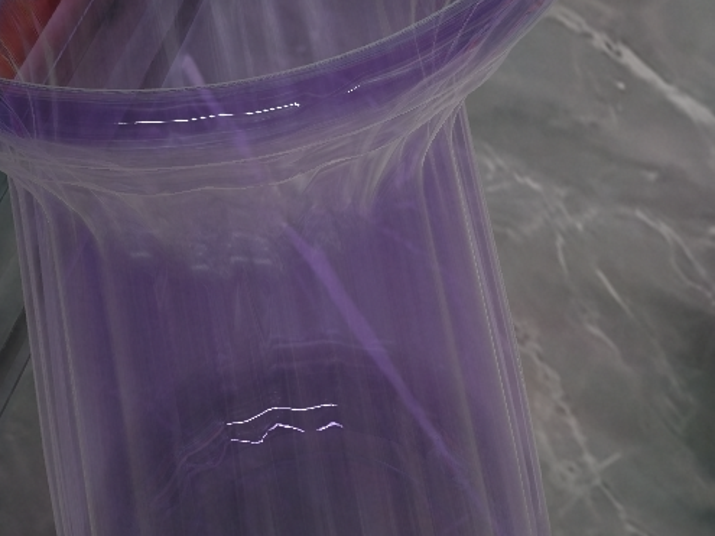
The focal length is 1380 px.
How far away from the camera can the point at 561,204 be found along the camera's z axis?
0.386 metres

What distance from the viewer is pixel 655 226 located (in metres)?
0.380

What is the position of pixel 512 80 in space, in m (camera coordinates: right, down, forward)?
(0.047, -0.057, 0.414)

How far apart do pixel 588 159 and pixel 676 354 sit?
6.8 cm

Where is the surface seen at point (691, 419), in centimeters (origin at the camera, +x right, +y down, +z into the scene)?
(8.4, 3.8, 34.5)

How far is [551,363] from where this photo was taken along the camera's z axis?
1.168 feet

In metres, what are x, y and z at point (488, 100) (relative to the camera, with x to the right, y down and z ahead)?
(0.039, -0.050, 0.410)

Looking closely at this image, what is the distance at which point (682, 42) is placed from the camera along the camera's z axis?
42.1cm

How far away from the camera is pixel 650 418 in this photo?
1.133 feet

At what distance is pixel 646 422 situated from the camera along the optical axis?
0.345 meters

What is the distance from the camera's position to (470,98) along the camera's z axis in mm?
411

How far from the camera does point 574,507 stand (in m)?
0.333

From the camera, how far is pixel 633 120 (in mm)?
403
